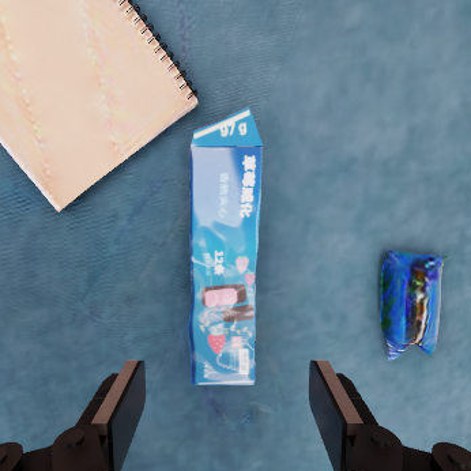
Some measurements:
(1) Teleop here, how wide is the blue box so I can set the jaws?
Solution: About 5.3 centimetres.
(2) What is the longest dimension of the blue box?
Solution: About 22.1 centimetres.
